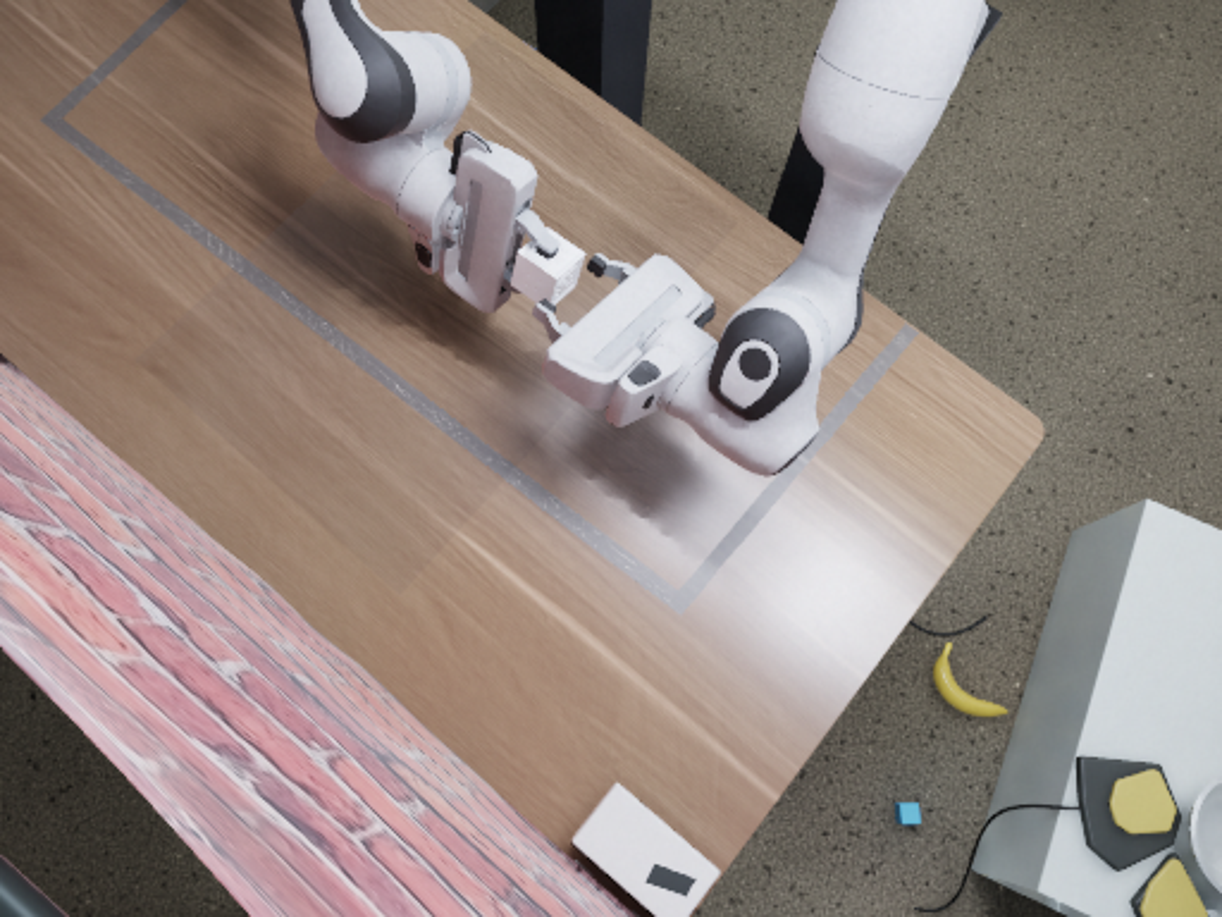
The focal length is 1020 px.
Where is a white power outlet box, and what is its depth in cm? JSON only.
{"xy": [659, 882], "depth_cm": 104.1}
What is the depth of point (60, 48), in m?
1.34
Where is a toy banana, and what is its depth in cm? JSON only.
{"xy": [974, 710], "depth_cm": 200.8}
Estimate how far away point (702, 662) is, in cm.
114.7
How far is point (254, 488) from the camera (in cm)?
118.9
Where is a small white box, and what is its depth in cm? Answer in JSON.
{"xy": [538, 285], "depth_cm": 104.0}
